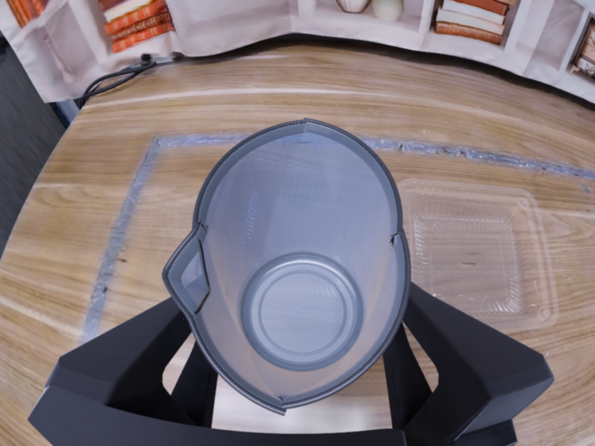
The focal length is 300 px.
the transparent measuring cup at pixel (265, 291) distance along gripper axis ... 0.027 meters
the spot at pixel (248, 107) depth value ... 0.361 meters
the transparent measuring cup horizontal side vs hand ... left
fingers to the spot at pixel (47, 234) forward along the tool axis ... 0.134 meters
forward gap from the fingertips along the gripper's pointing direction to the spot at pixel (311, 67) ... 0.381 meters
